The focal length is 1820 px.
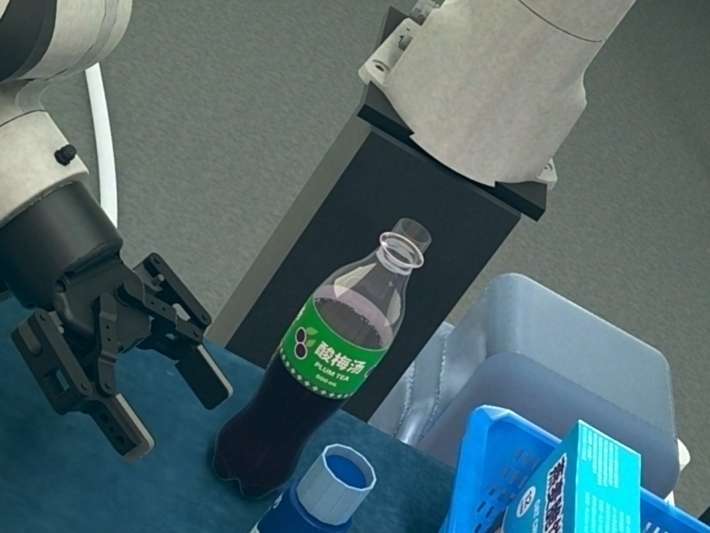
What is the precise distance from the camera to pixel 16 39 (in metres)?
0.990

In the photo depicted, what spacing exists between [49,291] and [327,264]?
439 millimetres

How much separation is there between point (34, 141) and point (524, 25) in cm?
44.8

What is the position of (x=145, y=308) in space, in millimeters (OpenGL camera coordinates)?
(-129, -26, -1127)

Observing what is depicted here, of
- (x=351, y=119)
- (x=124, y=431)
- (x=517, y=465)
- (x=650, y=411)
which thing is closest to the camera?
(x=124, y=431)

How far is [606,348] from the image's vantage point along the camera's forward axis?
5.634ft

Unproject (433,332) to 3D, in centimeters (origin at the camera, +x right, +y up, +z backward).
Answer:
(6.5, -5.5, -151.7)

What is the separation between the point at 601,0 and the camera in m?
1.373

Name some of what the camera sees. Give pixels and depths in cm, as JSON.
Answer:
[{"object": "blue basket", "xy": [497, 439], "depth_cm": 133.4}, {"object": "drink bottle", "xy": [313, 389], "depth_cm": 121.5}]

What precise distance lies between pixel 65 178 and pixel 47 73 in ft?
0.217

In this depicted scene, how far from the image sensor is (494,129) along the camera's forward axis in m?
1.426

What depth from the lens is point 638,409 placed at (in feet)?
5.457

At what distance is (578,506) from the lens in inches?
46.32

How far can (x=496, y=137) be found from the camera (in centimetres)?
143.0

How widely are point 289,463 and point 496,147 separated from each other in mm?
327

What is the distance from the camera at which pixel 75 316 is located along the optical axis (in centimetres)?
108.4

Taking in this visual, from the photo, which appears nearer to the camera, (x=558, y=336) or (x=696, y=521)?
(x=696, y=521)

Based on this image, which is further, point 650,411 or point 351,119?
point 650,411
